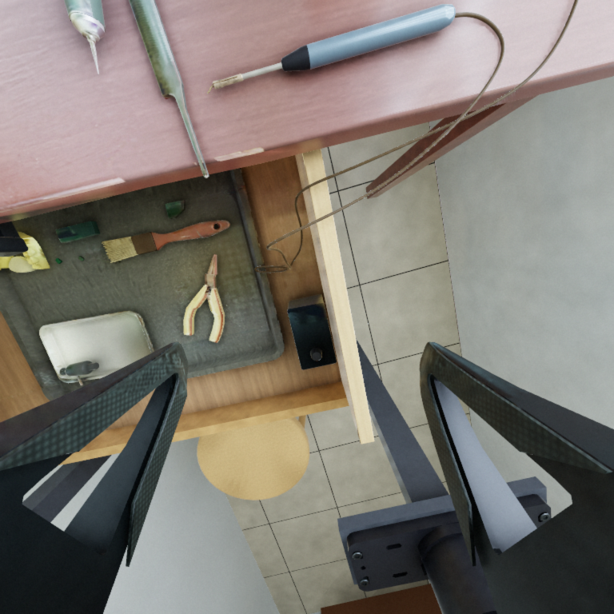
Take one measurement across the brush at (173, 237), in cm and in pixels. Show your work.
True size ≈ 17.1 cm
Edge pixels: (108, 251), (229, 226)
Apparent size = sqrt((229 - 108)^2 + (251 - 226)^2) = 124 px
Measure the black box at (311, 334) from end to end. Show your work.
True size ≈ 9.9 cm
Edge pixels: (303, 297), (319, 366)
Apparent size = sqrt((319 - 303)^2 + (366 - 297)^2) = 71 px
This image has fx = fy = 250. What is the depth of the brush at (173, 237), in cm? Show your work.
Depth = focal length * true size / apparent size = 250 * 17.1 / 124 = 34.5 cm
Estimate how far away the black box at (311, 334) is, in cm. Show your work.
Depth = focal length * true size / apparent size = 250 * 9.9 / 71 = 34.9 cm
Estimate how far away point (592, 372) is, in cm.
61.4
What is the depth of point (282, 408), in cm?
37.4
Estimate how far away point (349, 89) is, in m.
0.17
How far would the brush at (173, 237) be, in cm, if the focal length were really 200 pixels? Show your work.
Depth = focal length * true size / apparent size = 200 * 17.1 / 124 = 27.6 cm
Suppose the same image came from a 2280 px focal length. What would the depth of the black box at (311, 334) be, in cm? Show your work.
Depth = focal length * true size / apparent size = 2280 * 9.9 / 71 = 317.9 cm
